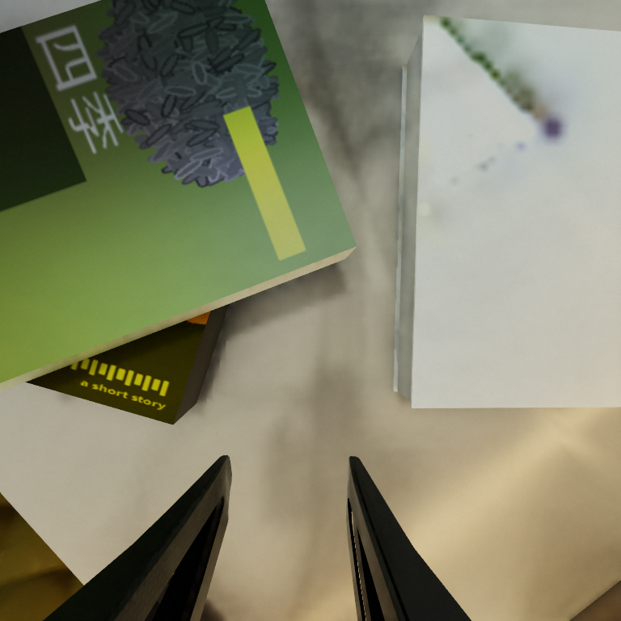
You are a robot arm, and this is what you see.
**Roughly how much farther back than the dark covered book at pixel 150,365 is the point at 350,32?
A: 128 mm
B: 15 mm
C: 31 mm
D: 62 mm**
C

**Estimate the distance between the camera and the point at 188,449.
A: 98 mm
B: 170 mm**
B

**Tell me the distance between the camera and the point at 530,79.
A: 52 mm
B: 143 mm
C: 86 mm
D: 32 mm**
B

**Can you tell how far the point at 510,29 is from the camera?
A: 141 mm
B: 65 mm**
A

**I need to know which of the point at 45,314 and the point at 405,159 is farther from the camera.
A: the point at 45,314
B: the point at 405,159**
B

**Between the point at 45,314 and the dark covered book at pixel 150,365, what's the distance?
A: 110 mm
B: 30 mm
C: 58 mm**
C

